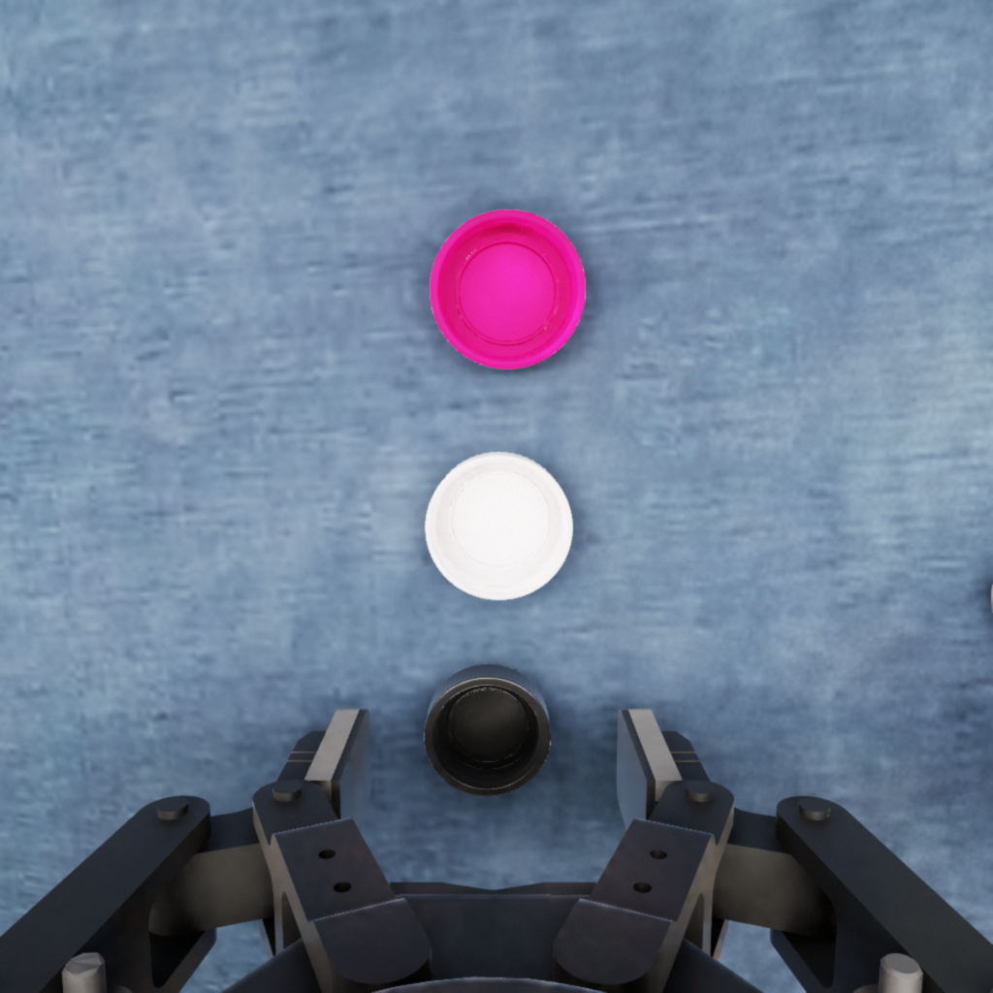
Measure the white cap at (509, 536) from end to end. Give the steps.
Real size ≈ 3.3 cm
Opposite edges: (447, 474), (551, 578)
Size in the image = √((551 - 447)² + (578 - 474)²) = 147 px
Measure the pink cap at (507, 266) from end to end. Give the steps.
Real size ≈ 3.3 cm
Opposite edges: (507, 209), (507, 369)
Size in the image = 369 - 209 = 160 px
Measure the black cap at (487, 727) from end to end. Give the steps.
Real size ≈ 3.0 cm
Opposite edges: (487, 664), (487, 796)
Size in the image = 796 - 664 = 132 px
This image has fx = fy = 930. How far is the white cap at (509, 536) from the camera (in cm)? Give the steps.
Depth = focal length × real size / size in the image = 930 × 3.3 / 147 = 20.9 cm
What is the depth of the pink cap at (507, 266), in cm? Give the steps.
Depth = focal length × real size / size in the image = 930 × 3.3 / 160 = 19.2 cm
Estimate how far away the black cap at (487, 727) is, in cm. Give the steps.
Depth = focal length × real size / size in the image = 930 × 3.0 / 132 = 21.1 cm
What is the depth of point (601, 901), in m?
0.124
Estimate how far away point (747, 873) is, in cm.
15.7
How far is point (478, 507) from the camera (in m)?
0.215
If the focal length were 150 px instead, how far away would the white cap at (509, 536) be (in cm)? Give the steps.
Depth = focal length × real size / size in the image = 150 × 3.3 / 147 = 3.4 cm
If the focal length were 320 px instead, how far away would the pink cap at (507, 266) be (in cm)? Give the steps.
Depth = focal length × real size / size in the image = 320 × 3.3 / 160 = 6.6 cm
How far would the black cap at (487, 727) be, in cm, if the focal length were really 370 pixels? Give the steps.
Depth = focal length × real size / size in the image = 370 × 3.0 / 132 = 8.4 cm
